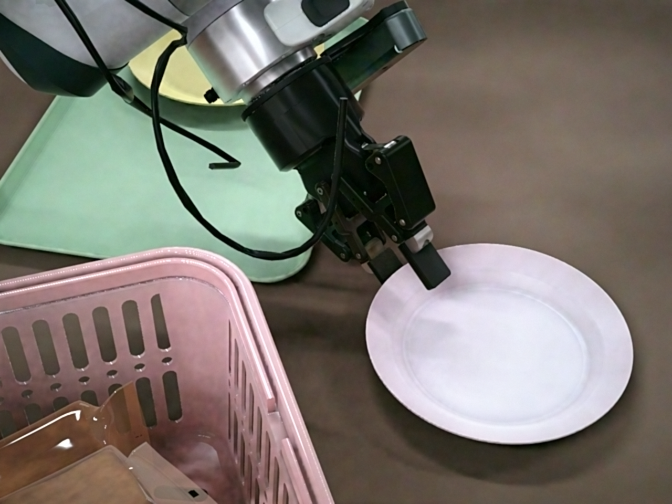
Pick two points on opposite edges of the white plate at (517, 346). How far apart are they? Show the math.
Real size ≈ 18.4 cm
Edges: (366, 321), (632, 366)
Size in the image = √((632 − 366)² + (366 − 321)²) = 270 px
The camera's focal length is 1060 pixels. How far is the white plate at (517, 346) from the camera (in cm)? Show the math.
Depth = focal length × real size / size in the image = 1060 × 18.4 / 270 = 72.2 cm
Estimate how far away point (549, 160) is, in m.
0.91
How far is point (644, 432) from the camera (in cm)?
70.5
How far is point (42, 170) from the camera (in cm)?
89.4
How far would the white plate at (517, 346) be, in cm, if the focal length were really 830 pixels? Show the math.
Depth = focal length × real size / size in the image = 830 × 18.4 / 270 = 56.6 cm
